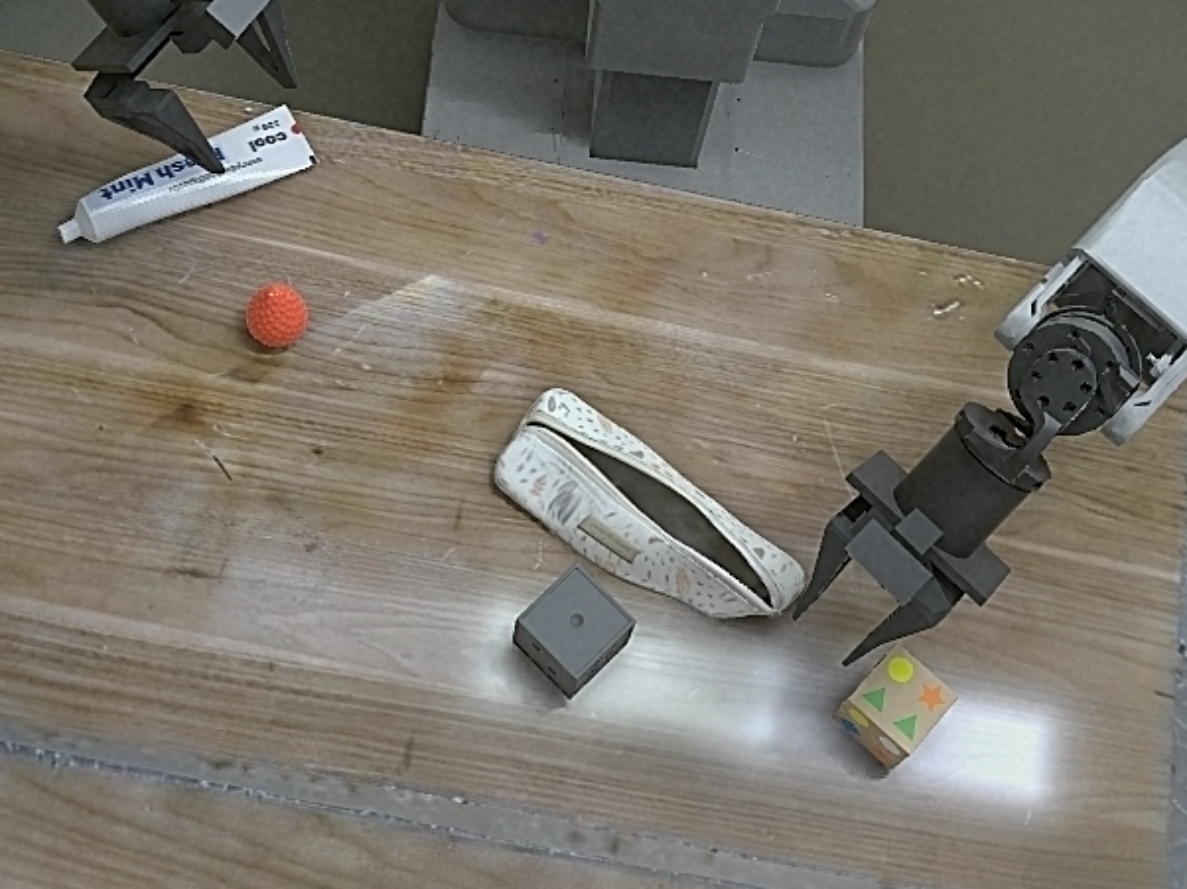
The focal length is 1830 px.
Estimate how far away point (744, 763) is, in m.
1.16
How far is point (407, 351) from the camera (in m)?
1.26
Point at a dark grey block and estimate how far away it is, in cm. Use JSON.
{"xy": [574, 619], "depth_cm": 113.9}
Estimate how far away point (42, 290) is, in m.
1.25
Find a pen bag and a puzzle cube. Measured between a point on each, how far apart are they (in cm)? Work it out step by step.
Pen bag: at (622, 533), depth ≈ 118.5 cm
Puzzle cube: at (907, 718), depth ≈ 113.3 cm
Offset across the image ≈ 20.6 cm
Depth offset = 118.5 - 113.3 = 5.2 cm
Distance = √(offset across the image² + depth offset²) = √(20.6² + 5.2²) = 21.2 cm
